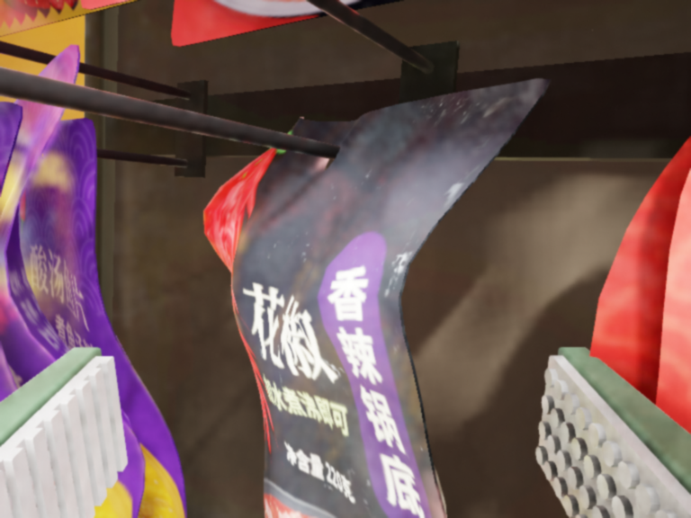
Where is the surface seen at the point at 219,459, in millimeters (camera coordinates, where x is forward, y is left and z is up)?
(338, 84, -134)

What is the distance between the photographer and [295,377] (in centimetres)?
17.0

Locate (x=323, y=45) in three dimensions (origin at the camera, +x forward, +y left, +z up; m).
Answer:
(0.273, 0.012, 0.115)

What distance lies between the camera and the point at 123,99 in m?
0.108

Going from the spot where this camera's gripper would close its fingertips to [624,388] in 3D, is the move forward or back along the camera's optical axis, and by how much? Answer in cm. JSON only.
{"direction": "back", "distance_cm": 2.4}

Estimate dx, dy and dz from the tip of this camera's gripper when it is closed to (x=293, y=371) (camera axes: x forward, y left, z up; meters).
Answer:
(0.070, 0.015, -0.013)

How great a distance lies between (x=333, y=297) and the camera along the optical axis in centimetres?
13.9

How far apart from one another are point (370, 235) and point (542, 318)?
119 millimetres

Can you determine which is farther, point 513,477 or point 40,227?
point 40,227

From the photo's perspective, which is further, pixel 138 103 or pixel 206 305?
pixel 206 305

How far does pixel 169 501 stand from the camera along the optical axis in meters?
0.234

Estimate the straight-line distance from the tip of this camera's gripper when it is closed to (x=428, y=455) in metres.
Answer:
0.040

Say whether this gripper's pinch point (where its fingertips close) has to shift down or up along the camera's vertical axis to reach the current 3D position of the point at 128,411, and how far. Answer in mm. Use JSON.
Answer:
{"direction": "down", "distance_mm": 44}

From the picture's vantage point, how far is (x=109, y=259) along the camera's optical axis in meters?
0.390

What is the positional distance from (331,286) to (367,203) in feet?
0.088

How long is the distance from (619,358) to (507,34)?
17.9cm

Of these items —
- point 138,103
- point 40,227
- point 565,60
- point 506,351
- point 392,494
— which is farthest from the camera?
point 40,227

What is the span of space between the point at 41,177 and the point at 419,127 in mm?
204

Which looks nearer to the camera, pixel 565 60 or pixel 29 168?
pixel 29 168

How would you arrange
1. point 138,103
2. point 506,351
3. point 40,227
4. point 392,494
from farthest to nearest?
point 40,227 > point 506,351 > point 392,494 > point 138,103

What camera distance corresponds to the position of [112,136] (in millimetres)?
366

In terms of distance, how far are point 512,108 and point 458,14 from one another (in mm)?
127

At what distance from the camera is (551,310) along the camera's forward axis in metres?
0.216

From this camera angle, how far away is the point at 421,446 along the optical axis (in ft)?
0.413

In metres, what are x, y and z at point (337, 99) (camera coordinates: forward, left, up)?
(0.255, 0.004, 0.080)

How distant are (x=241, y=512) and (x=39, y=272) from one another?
0.634ft

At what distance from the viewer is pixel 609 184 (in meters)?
0.201
